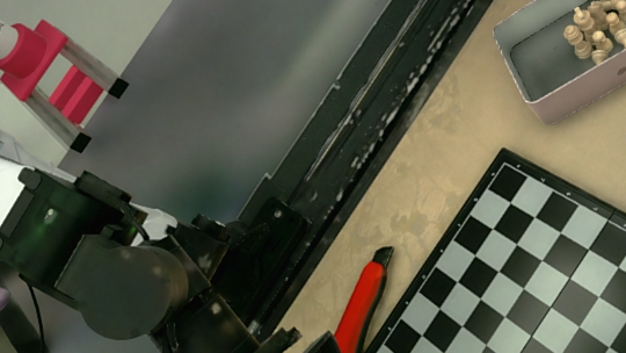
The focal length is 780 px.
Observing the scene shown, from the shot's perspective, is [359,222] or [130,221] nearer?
[130,221]

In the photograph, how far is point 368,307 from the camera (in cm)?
83.3

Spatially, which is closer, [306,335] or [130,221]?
[130,221]

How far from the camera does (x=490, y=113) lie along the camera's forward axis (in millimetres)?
847

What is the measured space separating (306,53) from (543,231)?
0.443 m

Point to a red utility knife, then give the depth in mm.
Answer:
(359, 316), 834 mm

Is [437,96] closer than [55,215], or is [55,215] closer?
[55,215]

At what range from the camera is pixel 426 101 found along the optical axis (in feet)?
3.023

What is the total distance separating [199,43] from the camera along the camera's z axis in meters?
1.202

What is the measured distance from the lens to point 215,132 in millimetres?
1100

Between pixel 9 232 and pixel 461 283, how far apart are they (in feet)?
1.366

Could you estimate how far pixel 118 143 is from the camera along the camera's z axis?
1.225m

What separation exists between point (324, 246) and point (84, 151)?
52.1cm

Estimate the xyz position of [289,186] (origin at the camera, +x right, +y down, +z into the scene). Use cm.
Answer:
(-2.9, 1.2, 97.6)

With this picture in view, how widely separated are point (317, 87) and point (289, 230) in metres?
0.201

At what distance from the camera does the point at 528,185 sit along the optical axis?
0.767 meters

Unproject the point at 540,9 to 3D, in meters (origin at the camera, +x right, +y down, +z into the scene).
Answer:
(0.244, -0.178, 0.818)

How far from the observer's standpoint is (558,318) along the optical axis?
69.9cm
